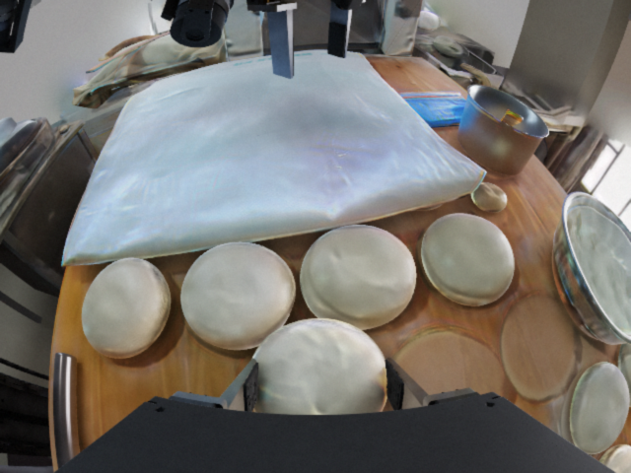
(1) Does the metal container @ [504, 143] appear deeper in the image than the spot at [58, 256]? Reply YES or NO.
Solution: NO.
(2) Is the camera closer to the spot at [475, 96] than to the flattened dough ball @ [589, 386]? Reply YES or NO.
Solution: NO.
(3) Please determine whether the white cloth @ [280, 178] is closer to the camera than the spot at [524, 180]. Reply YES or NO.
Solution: YES.
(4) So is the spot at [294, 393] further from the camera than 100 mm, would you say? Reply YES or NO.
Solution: YES.
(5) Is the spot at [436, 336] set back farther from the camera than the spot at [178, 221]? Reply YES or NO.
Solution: NO.
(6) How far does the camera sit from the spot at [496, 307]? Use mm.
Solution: 222 mm.
